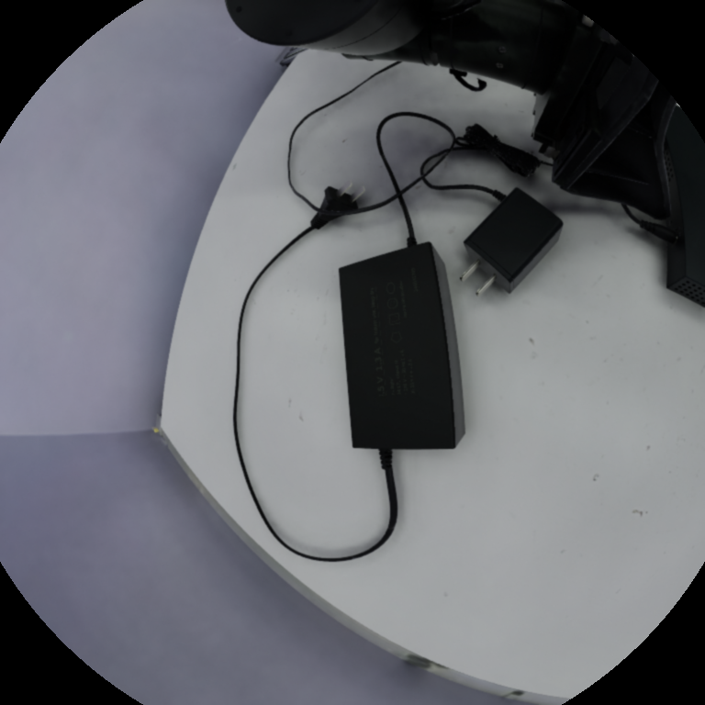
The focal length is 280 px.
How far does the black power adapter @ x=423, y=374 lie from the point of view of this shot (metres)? Somewhere near 0.134m.
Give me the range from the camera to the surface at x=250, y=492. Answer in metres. It's 0.249m away.
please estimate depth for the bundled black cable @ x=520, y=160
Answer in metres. Somewhere near 0.129m.
